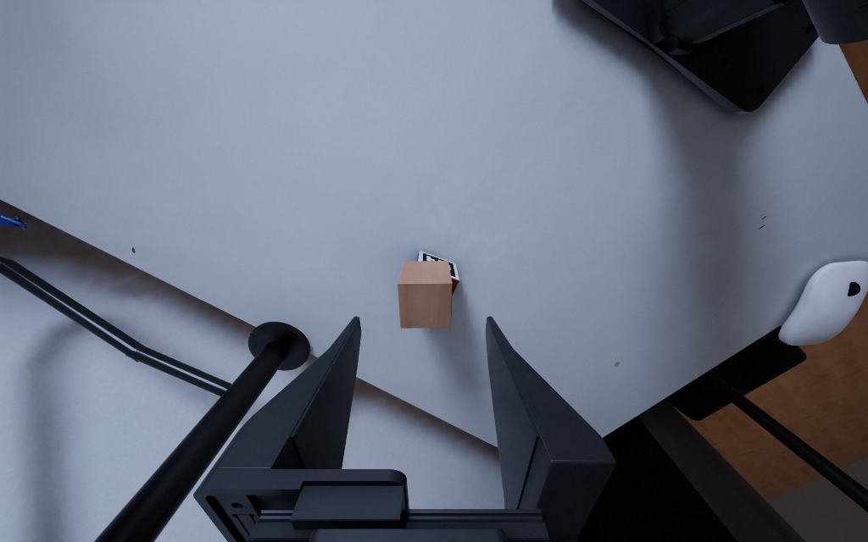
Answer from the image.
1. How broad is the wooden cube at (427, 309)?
38 mm
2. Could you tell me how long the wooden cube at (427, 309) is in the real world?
55 mm
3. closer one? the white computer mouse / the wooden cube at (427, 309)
the wooden cube
